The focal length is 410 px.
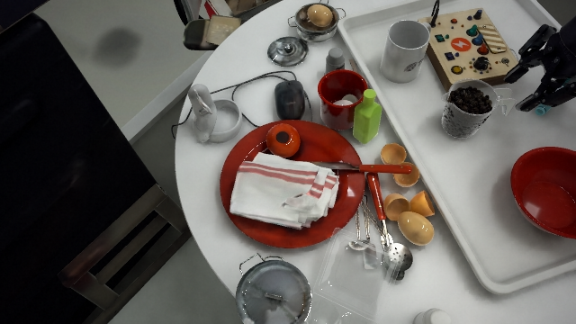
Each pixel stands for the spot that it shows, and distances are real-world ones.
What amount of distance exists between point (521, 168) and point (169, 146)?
1338 mm

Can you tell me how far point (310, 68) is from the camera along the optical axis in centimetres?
90.1

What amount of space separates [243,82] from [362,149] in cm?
29.1

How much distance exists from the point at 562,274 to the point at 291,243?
0.412 meters

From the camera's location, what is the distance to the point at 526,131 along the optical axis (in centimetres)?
78.2

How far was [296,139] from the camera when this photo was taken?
755 mm

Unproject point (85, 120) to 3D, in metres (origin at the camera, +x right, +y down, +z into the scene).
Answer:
(-0.469, -0.097, 0.957)

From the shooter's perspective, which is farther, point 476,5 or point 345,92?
point 476,5

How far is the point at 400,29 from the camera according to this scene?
834 mm

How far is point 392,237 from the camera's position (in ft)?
2.284

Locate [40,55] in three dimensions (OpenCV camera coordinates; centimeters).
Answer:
(-47.6, -20.5, 79.7)

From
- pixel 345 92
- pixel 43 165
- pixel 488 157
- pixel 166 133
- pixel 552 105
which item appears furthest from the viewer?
pixel 166 133

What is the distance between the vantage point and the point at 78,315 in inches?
51.46

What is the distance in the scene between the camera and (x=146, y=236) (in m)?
0.959

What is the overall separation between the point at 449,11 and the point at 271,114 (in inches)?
19.57

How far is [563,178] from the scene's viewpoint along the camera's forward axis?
714mm

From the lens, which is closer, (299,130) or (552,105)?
(552,105)
